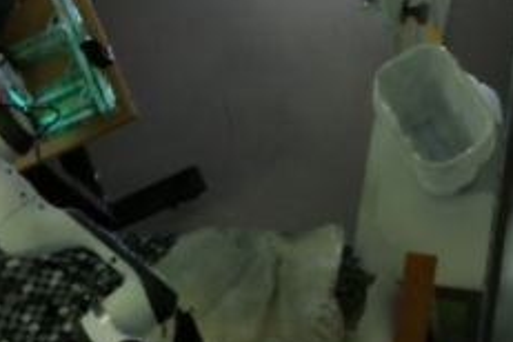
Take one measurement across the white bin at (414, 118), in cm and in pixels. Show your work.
True size ≈ 19.9 cm
Opposite edges: (395, 143), (477, 91)
Size in pixels = √((477 − 395)² + (143 − 91)²) = 97 px
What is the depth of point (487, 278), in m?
3.040
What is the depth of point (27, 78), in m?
2.523
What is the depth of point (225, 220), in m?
3.197
